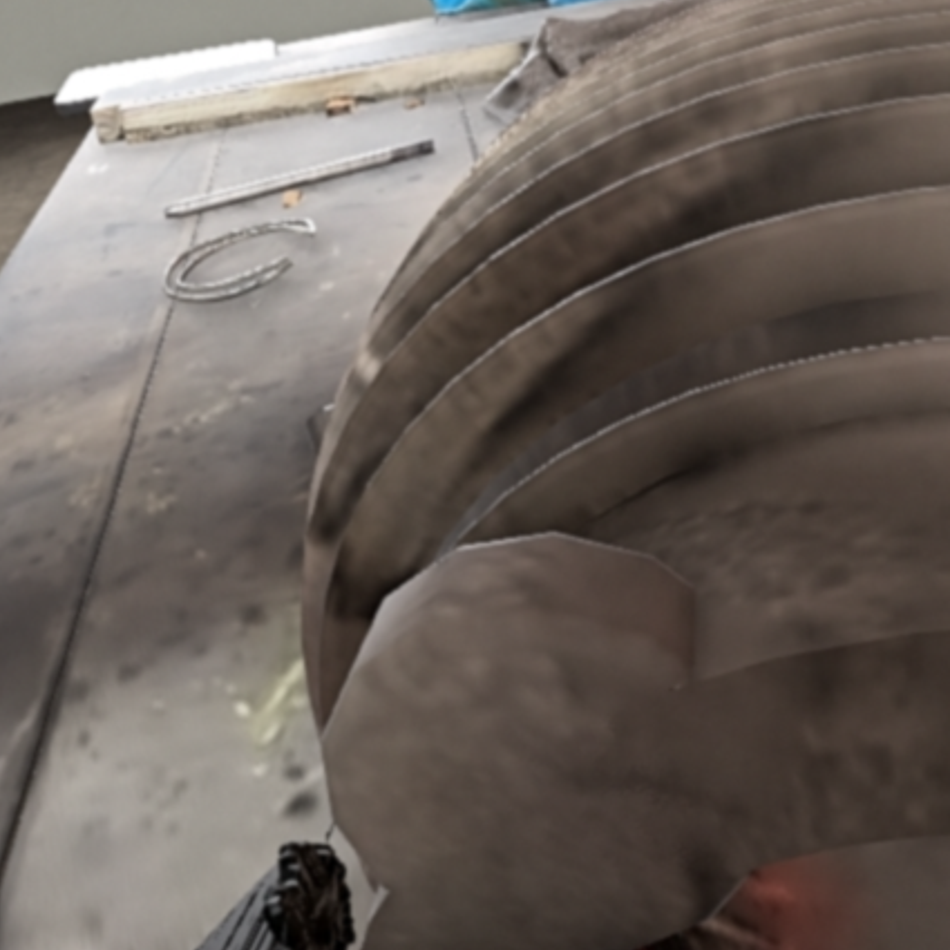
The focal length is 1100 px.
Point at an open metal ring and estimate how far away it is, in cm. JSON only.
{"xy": [242, 233], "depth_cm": 47.7}
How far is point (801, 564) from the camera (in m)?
0.064
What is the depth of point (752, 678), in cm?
5.8
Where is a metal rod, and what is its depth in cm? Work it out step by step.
Location: (262, 186)
Edges: (165, 213), (433, 146)
Span in pixels = sqrt((433 - 165)**2 + (213 - 146)**2) = 276 px
True span ~ 12.9 cm
Distance from the camera = focal length * true span / span in pixels = 1100 * 12.9 / 276 = 51.4 cm
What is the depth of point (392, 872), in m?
0.071
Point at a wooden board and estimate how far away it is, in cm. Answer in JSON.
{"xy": [191, 101], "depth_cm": 60.7}
